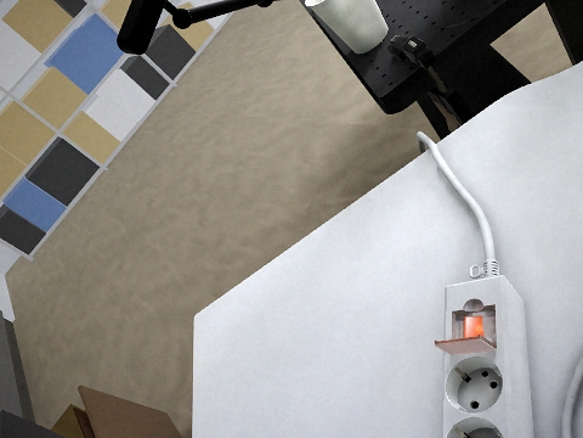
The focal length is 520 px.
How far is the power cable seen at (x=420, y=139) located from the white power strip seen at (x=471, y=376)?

30.8 centimeters

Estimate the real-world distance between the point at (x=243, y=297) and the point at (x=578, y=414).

40.1 centimeters

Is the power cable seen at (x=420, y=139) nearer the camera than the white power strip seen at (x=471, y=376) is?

No

